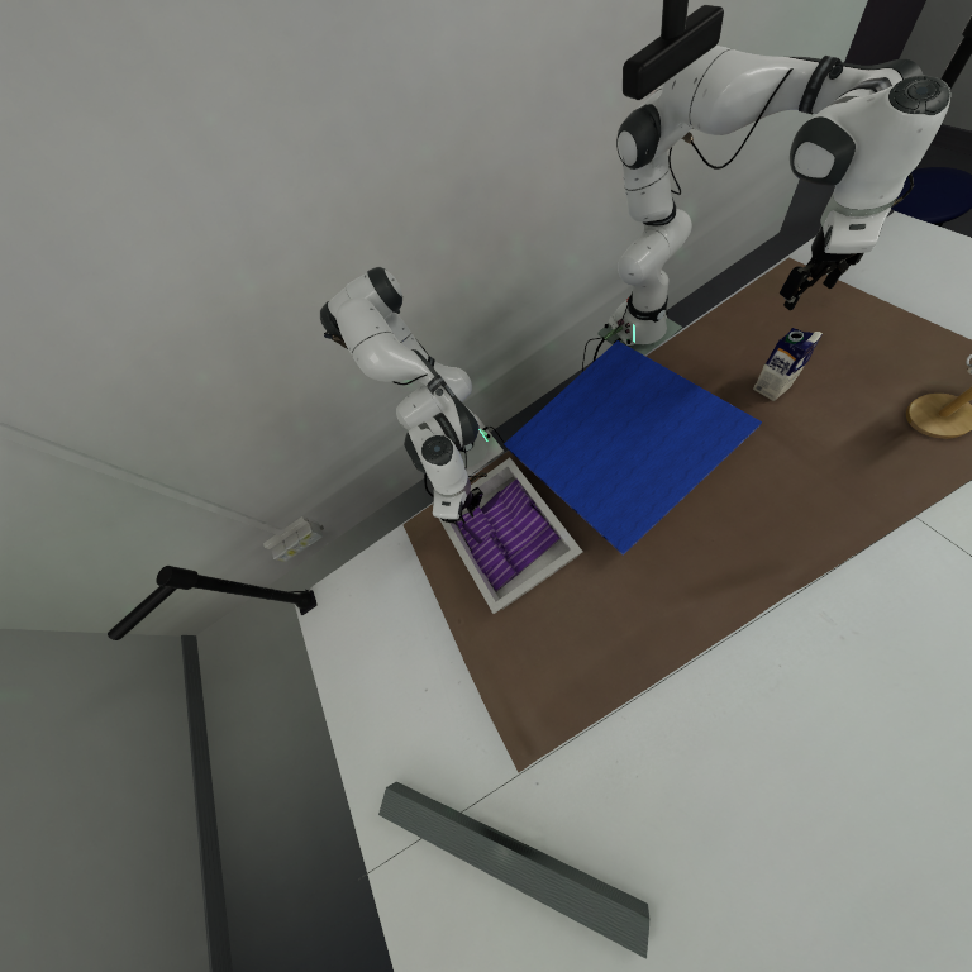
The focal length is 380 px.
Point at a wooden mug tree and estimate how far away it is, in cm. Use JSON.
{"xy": [948, 417], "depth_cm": 93.0}
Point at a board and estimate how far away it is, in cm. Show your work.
Position in the image: (652, 415)
Endpoints: (563, 499), (688, 380)
Size in the image = √((688 − 563)² + (499 − 380)²) = 173 px
Actual size ≈ 50.1 cm
Distance from the camera = focal length × actual size / size in the image = 380 × 50.1 / 173 = 110.0 cm
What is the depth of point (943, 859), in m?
0.68
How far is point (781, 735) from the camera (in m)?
0.81
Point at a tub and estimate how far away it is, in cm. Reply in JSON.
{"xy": [501, 600], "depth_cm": 102.5}
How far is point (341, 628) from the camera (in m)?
1.23
